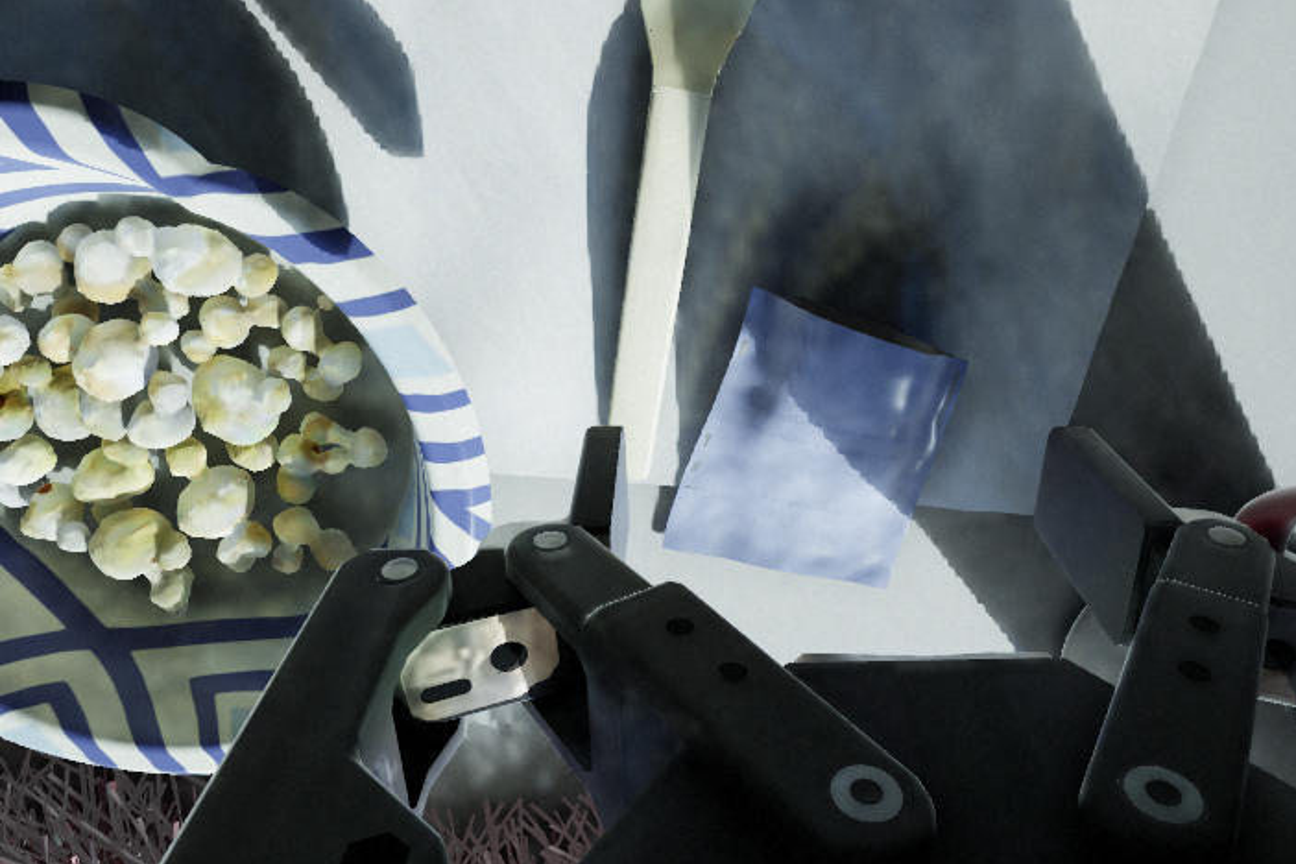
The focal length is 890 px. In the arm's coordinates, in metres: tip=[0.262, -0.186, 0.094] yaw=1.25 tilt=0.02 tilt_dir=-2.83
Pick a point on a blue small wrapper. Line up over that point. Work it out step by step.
Blue small wrapper: at (822, 383)
Going straight down, the gripper lands at: (815, 423)
Offset right in the picture ≈ 0.001 m
Offset up in the picture ≈ 0.011 m
Picture right, in the arm's axes = (cos(yaw), sin(yaw)) = (cos(1.25), sin(1.25)) = (0.315, 0.949)
Picture up, in the arm's axes = (-sin(yaw), cos(yaw)) = (-0.949, 0.315)
Move = offset right × picture right + offset up × picture up = 0.001 × (0.315, 0.949) + 0.011 × (-0.949, 0.315) = (-0.010, 0.004) m
New position = tip + move = (0.262, -0.186) + (-0.010, 0.004) = (0.252, -0.182) m
Distance to move = √((-0.010)² + 0.004²) = 0.011 m
Lined up already (within 0.02 m)? 0.011 < 0.02, so yes
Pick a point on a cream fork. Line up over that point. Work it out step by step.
Cream fork: at (704, 10)
Going straight down, the gripper lands at: (815, 423)
Offset right in the picture ≈ -0.023 m
Offset up in the picture ≈ 0.079 m
Picture right, in the arm's axes = (cos(yaw), sin(yaw)) = (cos(1.25), sin(1.25)) = (0.315, 0.949)
Picture up, in the arm's axes = (-sin(yaw), cos(yaw)) = (-0.949, 0.315)
Move = offset right × picture right + offset up × picture up = -0.023 × (0.315, 0.949) + 0.079 × (-0.949, 0.315) = (-0.082, 0.003) m
New position = tip + move = (0.262, -0.186) + (-0.082, 0.003) = (0.180, -0.183) m
Distance to move = √((-0.082)² + 0.003²) = 0.082 m
Lined up already (within 0.02 m)? 0.082 ≥ 0.02, so no
